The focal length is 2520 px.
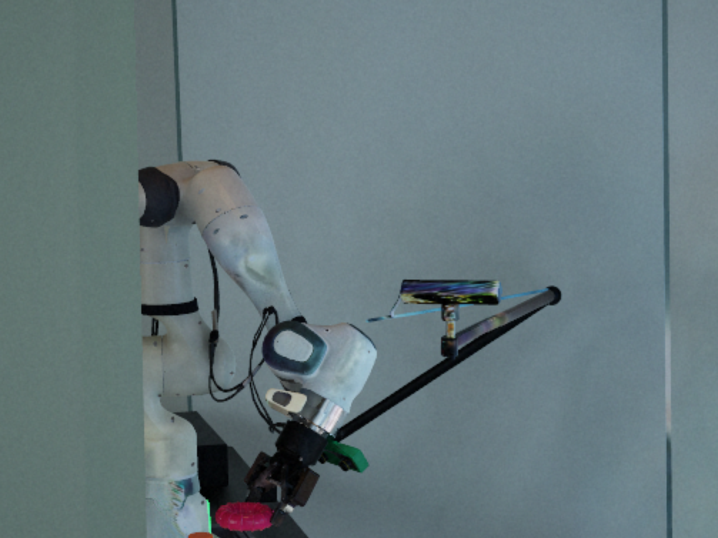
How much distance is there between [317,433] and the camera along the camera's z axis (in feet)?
13.43

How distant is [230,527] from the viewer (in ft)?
13.23

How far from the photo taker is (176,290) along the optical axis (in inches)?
174.06

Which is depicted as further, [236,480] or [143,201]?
[236,480]

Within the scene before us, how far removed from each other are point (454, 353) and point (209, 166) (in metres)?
0.54

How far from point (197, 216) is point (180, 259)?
7.30 inches

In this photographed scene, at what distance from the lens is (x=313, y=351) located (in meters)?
4.11

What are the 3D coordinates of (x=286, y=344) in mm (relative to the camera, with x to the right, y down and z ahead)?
(-119, 124, 4122)

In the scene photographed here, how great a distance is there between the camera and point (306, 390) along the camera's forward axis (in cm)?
410.3

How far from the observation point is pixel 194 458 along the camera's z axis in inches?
176.98

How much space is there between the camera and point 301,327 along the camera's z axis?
4135mm

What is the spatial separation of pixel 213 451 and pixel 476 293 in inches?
40.77

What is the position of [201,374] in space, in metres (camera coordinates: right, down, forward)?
(-0.277, 0.186, 4.440)

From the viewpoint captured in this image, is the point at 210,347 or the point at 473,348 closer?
the point at 210,347

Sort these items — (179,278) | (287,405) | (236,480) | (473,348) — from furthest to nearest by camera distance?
(236,480), (473,348), (179,278), (287,405)

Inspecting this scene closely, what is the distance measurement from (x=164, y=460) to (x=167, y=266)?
34.7 cm

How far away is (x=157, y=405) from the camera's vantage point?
4.46 meters
